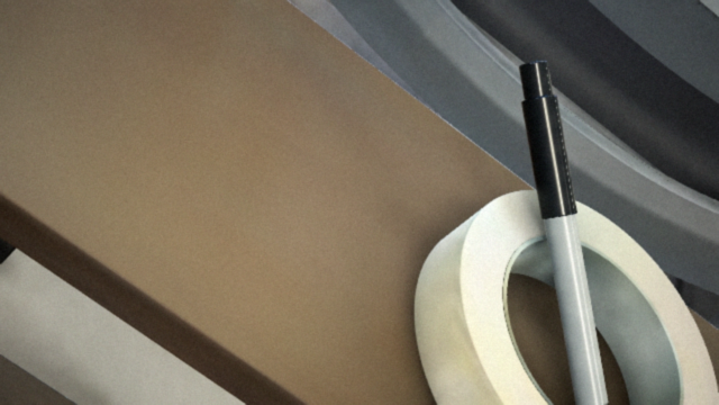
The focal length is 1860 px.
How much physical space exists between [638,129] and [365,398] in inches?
35.31

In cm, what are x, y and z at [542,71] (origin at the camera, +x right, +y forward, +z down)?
(6.0, 61.0, -4.3)

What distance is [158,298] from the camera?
0.531 meters

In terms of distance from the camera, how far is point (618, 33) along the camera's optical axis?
4.812 ft

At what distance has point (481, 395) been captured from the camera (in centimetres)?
56.6

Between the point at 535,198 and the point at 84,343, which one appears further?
the point at 84,343

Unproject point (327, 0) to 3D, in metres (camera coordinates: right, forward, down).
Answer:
(-0.035, 2.040, -0.221)

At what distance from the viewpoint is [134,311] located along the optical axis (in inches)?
21.05

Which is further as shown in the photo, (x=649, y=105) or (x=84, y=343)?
(x=84, y=343)

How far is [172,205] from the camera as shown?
0.553 meters

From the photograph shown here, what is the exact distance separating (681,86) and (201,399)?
0.507 meters

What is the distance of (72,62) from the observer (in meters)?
0.557

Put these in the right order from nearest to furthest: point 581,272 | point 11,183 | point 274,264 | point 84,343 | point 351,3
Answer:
point 11,183 < point 274,264 < point 581,272 < point 351,3 < point 84,343

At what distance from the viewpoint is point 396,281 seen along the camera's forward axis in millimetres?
597

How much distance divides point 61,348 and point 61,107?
1059 millimetres

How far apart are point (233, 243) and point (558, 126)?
0.396ft

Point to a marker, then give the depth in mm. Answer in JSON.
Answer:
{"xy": [573, 316], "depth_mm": 608}

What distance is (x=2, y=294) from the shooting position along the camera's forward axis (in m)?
1.569
